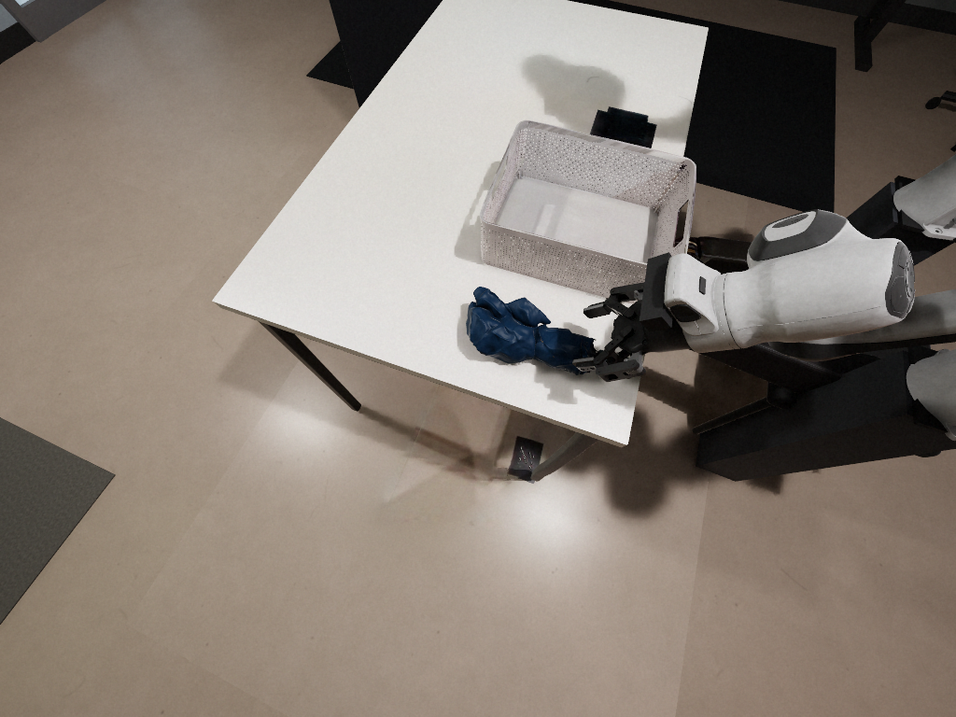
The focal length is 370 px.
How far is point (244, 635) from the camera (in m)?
1.11
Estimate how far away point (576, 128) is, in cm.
91.5
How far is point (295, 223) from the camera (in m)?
0.78
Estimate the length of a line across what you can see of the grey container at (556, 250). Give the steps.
True size ≈ 30.5 cm
Opposite edges: (569, 288), (607, 138)
Apparent size = √((607 - 569)² + (288 - 138)²) = 155 px
